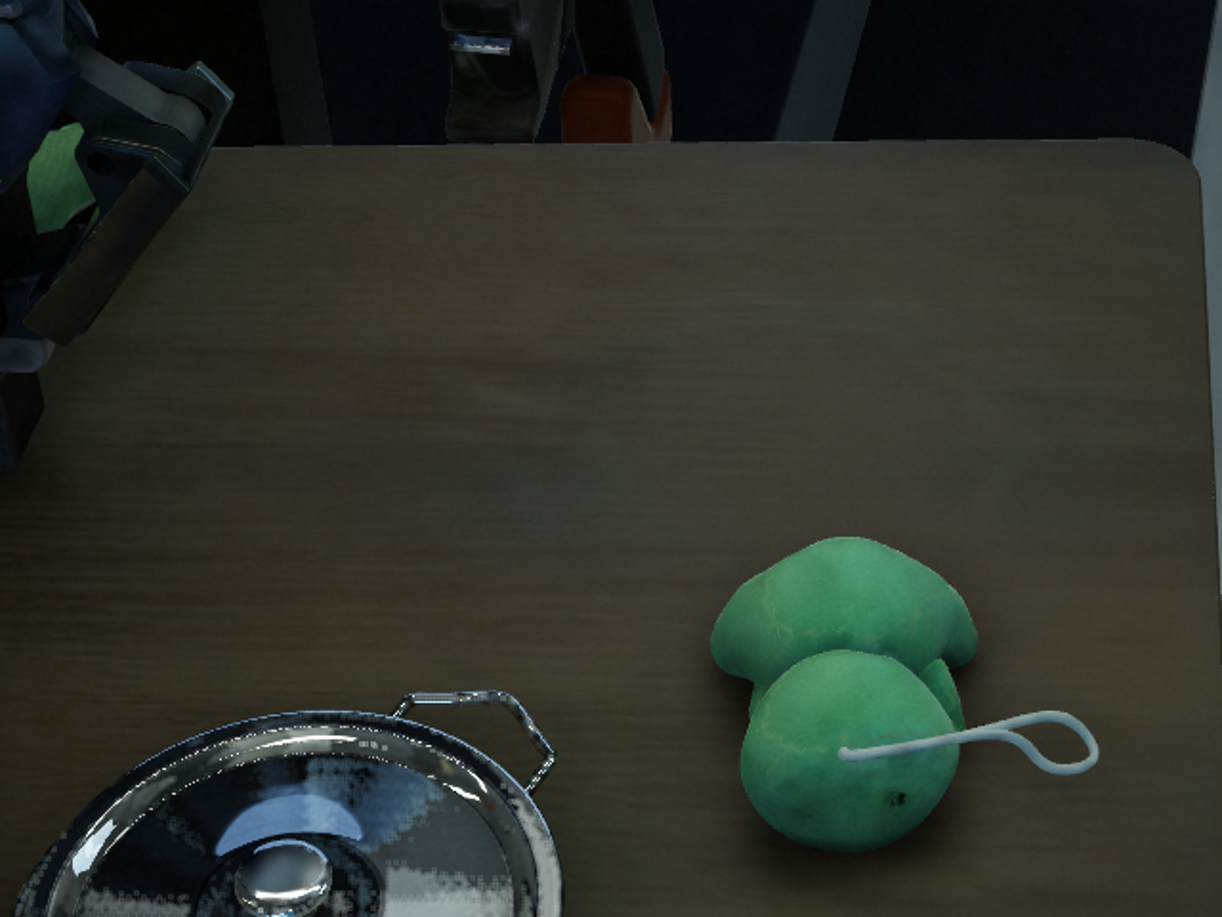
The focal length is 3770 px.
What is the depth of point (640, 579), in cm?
78.1
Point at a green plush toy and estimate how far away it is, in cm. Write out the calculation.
Position in the image: (884, 639)
Edges: (835, 536), (935, 805)
Span in pixels = √((935 - 835)² + (805 - 536)²) = 287 px
Real span ≈ 5.8 cm
Distance from the camera = focal length × real span / span in pixels = 3770 × 5.8 / 287 = 76.2 cm
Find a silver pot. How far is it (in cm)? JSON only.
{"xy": [541, 772], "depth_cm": 70.7}
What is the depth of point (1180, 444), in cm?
80.0
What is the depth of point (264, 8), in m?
1.066
